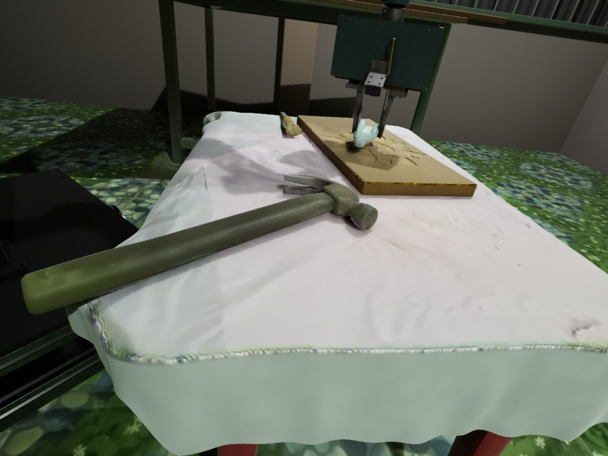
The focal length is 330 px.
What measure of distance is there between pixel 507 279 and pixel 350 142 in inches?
13.92

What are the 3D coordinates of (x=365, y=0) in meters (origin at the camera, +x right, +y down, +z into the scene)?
(0.217, -0.801, 1.170)

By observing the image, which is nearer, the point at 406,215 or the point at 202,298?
the point at 202,298

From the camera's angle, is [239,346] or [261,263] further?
[261,263]

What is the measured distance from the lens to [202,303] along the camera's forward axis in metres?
0.247

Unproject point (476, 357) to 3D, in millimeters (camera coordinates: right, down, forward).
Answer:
(127, 95, 244)

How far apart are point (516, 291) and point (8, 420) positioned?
0.651 meters

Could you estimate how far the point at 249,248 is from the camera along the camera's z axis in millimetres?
313

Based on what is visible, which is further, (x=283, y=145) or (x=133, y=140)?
(x=133, y=140)

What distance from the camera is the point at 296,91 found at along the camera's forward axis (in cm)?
237.1

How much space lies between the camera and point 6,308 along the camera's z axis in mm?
467

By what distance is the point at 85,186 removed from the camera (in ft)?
4.420

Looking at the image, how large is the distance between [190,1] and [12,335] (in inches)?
54.37

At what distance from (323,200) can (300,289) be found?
5.02 inches

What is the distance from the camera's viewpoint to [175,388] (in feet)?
0.711

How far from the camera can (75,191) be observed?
30.44 inches

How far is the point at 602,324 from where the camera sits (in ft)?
0.909
